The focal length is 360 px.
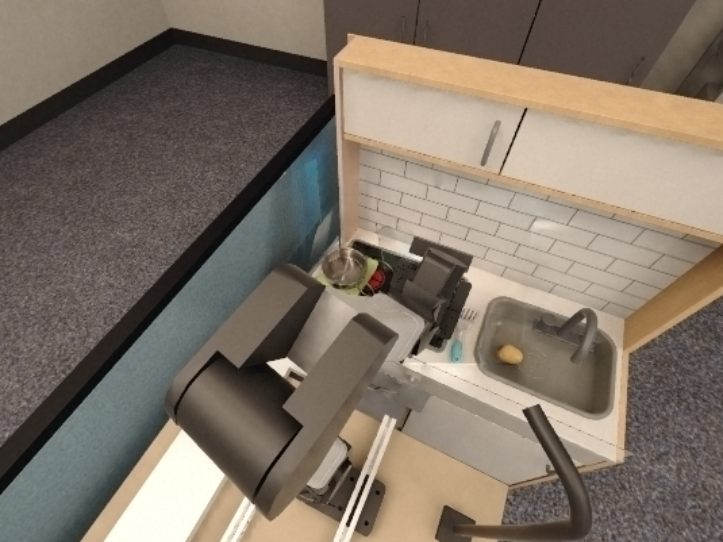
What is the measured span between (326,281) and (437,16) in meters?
1.279

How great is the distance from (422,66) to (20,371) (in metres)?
1.572

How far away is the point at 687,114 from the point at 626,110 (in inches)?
2.54

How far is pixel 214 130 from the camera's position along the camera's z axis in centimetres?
201.8

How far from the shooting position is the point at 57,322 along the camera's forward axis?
130.0cm

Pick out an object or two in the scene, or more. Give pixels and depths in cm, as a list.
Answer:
- silver metal pot (339, 275): 79.4 cm

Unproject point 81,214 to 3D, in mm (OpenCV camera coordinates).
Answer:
(-1311, -266, 1626)

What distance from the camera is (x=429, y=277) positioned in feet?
1.501

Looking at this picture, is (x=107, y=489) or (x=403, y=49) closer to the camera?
(x=403, y=49)

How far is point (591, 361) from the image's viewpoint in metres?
0.751

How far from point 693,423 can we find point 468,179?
1.153m

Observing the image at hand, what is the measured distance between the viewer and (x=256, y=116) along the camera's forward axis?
209.9 cm

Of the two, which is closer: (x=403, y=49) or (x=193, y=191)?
(x=403, y=49)

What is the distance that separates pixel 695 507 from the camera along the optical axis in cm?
102.1

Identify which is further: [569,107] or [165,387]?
[165,387]

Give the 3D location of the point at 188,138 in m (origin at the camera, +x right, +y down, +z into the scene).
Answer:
(-0.968, -0.738, 1.972)

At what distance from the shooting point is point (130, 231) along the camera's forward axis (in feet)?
5.142

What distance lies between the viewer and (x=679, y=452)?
1.102 metres
